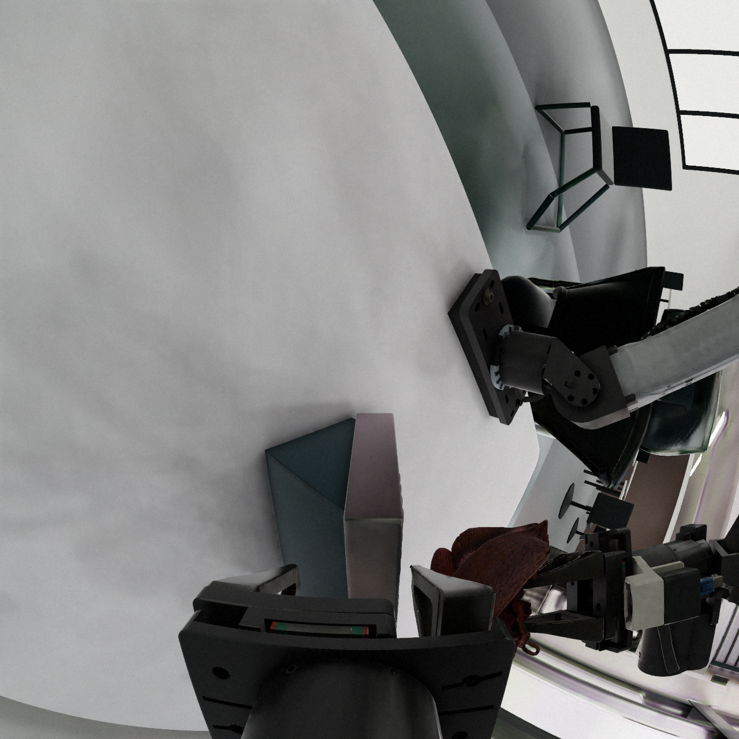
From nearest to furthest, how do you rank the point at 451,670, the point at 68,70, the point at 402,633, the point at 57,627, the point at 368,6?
the point at 451,670 < the point at 68,70 < the point at 57,627 < the point at 368,6 < the point at 402,633

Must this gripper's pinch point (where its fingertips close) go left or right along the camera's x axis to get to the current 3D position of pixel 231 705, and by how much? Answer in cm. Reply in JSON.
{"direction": "left", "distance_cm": 3.7}

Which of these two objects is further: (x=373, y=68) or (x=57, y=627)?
(x=373, y=68)

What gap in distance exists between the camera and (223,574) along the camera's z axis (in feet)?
0.781

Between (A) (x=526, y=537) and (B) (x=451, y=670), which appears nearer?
(B) (x=451, y=670)

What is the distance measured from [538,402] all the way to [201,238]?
3.325 ft

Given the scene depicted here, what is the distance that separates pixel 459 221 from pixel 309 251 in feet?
0.589

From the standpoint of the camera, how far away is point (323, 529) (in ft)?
0.679

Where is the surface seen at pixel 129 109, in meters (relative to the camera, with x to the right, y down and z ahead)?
(-0.124, -0.134, 0.137)

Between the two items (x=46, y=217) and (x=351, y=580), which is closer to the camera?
(x=46, y=217)

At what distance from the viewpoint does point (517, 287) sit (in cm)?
111.9

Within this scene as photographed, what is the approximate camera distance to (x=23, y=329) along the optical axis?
0.129 m

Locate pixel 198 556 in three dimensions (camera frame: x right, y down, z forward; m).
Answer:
(-0.117, 0.129, 0.222)

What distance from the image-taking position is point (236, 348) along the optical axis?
0.218 m

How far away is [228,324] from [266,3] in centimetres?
22.0

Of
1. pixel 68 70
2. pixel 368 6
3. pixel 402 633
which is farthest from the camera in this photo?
pixel 402 633

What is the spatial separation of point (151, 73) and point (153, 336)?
0.148 metres

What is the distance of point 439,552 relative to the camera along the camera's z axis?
0.310 metres

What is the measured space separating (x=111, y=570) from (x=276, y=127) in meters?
0.296

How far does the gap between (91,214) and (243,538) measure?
0.229 m

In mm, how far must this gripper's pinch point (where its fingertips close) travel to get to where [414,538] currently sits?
251

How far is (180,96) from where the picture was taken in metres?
0.153

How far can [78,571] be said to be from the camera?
0.160m

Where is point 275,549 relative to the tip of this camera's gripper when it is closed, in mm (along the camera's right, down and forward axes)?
(-66, 31, 86)

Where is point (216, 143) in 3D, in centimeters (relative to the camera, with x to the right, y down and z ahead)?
(-8.6, -12.7, 17.6)

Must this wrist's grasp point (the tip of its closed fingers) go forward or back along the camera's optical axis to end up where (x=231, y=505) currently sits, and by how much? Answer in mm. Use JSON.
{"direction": "forward", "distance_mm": 51}

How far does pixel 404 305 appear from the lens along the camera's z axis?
314 millimetres
